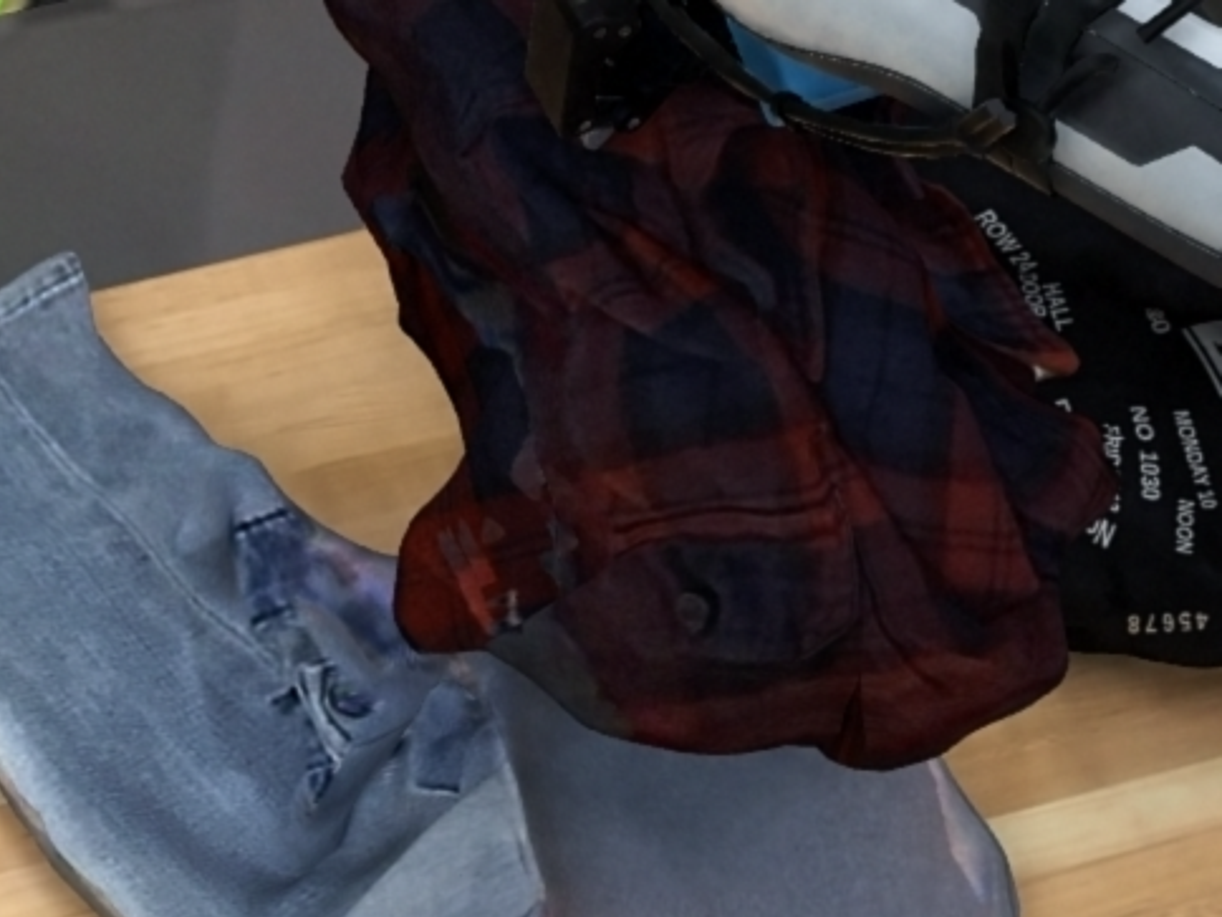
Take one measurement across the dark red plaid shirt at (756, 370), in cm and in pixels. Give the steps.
Physical size ≈ 19.8 cm
Edges: (452, 401), (1065, 340)
Apparent size = sqrt((1065 - 452)^2 + (401 - 340)^2) = 616 px
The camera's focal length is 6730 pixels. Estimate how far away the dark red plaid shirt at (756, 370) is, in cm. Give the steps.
Distance from the camera = focal length * physical size / apparent size = 6730 * 19.8 / 616 = 216.3 cm
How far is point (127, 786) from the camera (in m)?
2.33
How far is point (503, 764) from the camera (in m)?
2.25
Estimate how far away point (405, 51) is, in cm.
213.2
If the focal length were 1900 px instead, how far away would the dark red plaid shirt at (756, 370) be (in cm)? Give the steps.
Distance from the camera = focal length * physical size / apparent size = 1900 * 19.8 / 616 = 61.1 cm
